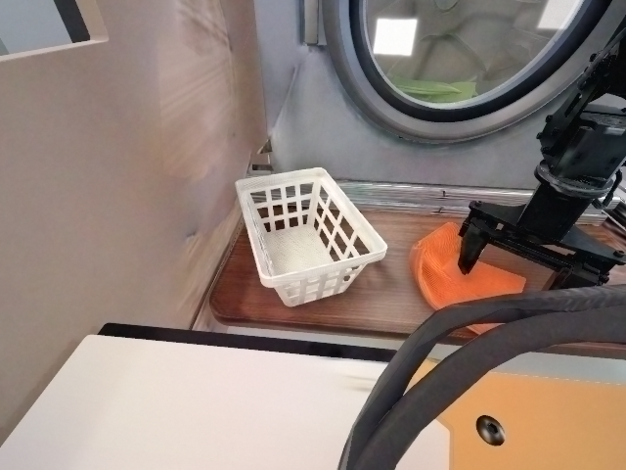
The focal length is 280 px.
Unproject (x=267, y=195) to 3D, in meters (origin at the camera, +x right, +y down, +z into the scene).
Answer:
(-0.050, -0.043, 0.309)

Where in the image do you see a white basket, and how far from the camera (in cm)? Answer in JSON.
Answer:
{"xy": [291, 250], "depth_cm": 30.7}

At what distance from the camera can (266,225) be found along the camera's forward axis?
0.342 meters

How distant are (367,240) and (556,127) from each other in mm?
142

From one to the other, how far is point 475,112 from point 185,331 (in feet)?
1.044

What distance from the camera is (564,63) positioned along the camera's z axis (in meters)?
0.244

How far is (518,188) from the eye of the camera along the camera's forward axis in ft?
1.107

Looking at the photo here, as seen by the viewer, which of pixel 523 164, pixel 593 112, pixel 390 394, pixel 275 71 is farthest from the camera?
pixel 523 164

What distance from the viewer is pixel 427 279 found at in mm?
271

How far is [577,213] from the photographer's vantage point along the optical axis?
0.183 m

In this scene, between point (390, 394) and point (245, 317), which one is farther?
point (245, 317)

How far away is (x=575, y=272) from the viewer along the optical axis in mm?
197

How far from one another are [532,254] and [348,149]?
20.2cm

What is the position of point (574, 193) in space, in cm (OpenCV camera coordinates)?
(16.1, -2.6, 17.3)

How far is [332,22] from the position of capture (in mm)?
233

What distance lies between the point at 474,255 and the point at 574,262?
6.3 centimetres

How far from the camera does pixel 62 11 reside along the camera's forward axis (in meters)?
0.140
